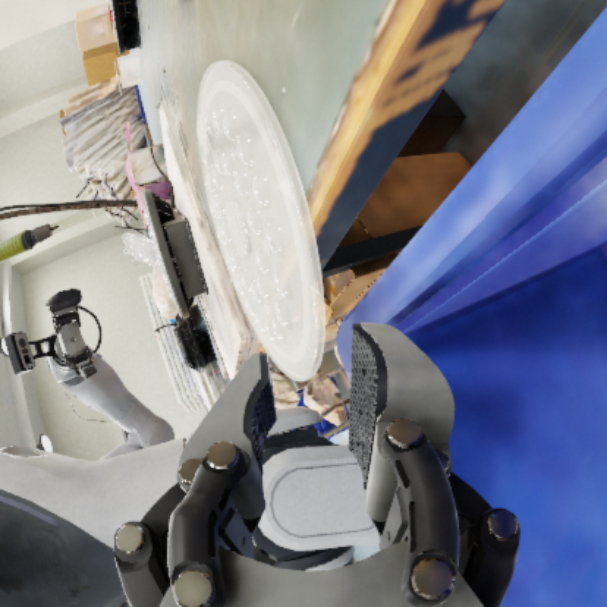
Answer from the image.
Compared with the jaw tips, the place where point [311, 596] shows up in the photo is lower.
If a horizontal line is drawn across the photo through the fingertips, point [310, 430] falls below it.
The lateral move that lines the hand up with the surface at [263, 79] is 16 millimetres left.
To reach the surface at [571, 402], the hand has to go right.
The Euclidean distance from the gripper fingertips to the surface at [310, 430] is 380 millimetres.
